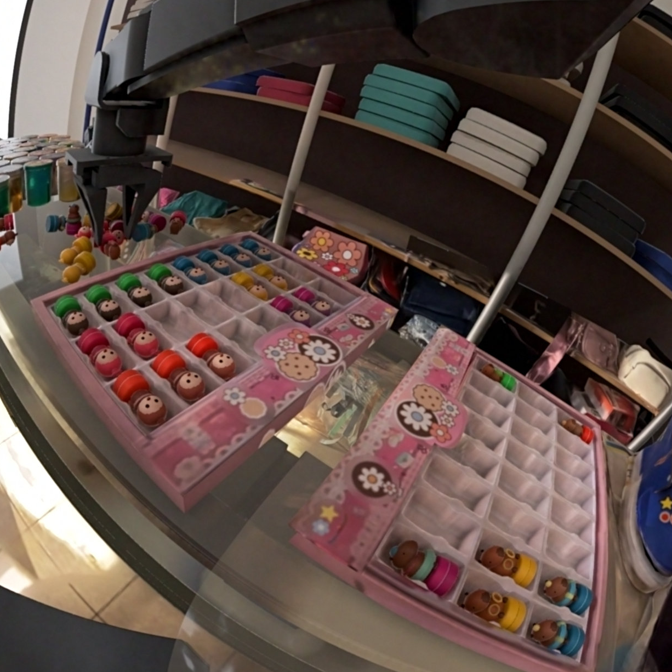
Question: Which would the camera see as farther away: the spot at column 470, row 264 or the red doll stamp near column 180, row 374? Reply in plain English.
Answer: Farther: the spot at column 470, row 264

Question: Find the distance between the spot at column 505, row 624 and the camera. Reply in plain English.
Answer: Approximately 0.13 metres.

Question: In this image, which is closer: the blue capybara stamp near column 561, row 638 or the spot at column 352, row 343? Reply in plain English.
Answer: Going with the blue capybara stamp near column 561, row 638.

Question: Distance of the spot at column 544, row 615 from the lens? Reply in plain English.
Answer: Approximately 0.14 metres.

